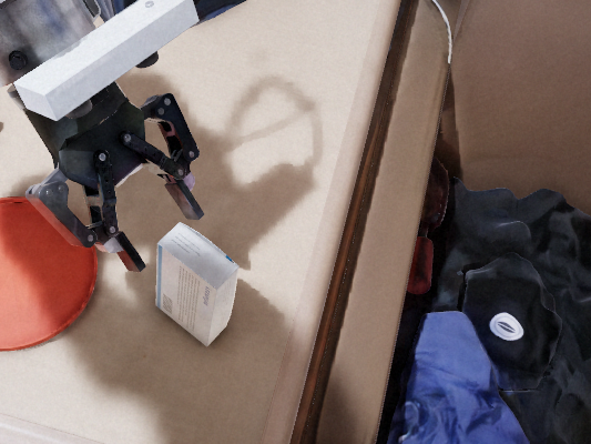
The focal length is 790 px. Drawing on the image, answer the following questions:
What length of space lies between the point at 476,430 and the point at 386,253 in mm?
231

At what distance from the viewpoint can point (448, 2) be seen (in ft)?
3.724

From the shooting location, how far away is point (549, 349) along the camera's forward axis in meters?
1.007

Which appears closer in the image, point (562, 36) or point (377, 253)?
point (377, 253)

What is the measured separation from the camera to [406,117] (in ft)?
3.339

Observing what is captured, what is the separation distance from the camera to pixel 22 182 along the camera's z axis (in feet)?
2.622

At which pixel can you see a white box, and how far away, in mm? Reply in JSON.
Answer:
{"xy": [205, 280], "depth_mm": 640}

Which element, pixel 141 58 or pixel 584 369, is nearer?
pixel 141 58

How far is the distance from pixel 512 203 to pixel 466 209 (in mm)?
66

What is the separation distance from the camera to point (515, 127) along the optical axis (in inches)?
44.29

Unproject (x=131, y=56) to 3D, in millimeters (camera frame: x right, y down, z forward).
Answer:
(-109, -110, 527)

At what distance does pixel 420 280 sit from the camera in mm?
1001

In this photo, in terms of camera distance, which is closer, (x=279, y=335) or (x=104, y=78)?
(x=104, y=78)

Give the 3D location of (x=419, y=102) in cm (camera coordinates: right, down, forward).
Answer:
(16.2, -15.5, 103.3)

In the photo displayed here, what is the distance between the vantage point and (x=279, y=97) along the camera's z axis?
35.47 inches

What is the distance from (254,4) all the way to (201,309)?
443 millimetres

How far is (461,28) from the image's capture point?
1054mm

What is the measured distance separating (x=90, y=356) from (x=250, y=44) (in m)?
0.417
